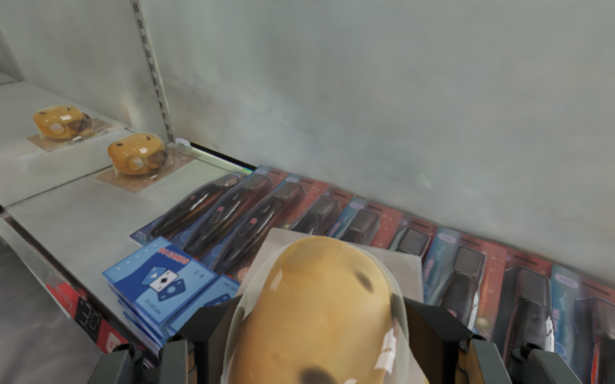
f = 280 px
Of the pair the point at (x=398, y=223) and the point at (x=461, y=374), the one farther out is the point at (x=398, y=223).
In terms of distance to the camera, between the yellow toy pack at pixel (x=133, y=158) and the tool pack at pixel (x=218, y=216) the larger belongs to the yellow toy pack.
By my estimate, the point at (x=180, y=238) is 359 mm from the camera.
